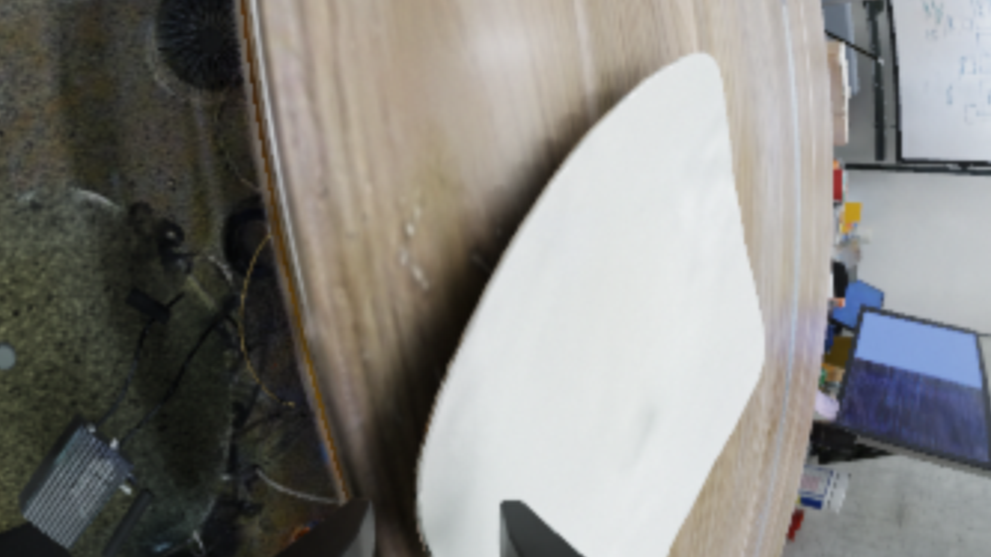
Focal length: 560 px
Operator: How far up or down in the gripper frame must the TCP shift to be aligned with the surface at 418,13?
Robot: 4.2 in up
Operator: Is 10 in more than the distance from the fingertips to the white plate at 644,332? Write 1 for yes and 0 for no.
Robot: 1
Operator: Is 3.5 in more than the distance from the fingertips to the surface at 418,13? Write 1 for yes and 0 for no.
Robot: 0
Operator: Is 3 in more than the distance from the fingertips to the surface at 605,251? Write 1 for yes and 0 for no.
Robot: 0
